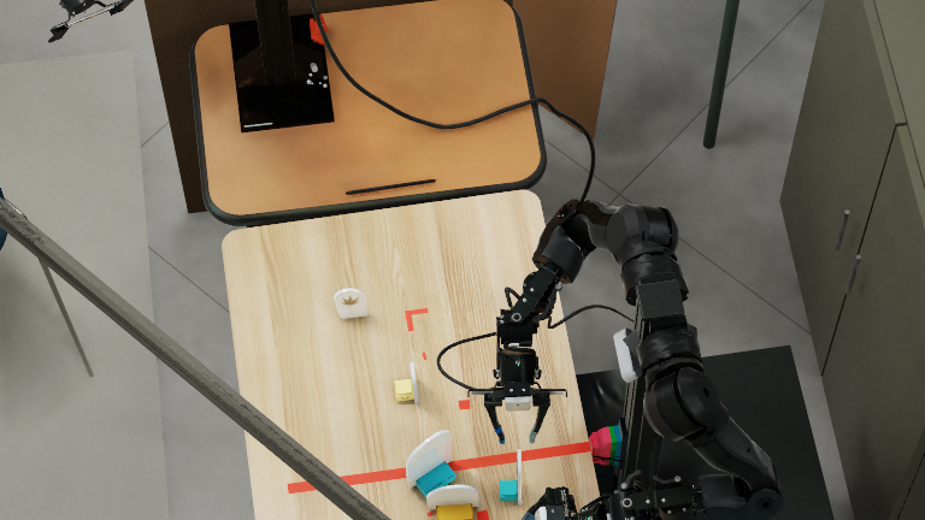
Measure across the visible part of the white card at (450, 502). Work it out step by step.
Physical size ≈ 8.9 cm
Endpoints: (427, 502), (478, 502)
Size in the image = 478 − 427 = 51 px
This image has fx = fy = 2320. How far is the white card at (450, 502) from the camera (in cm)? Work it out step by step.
Distance = focal length × physical size / size in the image = 2320 × 8.9 / 51 = 404.9 cm
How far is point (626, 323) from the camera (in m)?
5.083
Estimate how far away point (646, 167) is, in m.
5.280
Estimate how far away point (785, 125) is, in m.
5.335
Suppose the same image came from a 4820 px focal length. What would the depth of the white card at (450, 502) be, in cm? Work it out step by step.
Distance = focal length × physical size / size in the image = 4820 × 8.9 / 51 = 841.1 cm
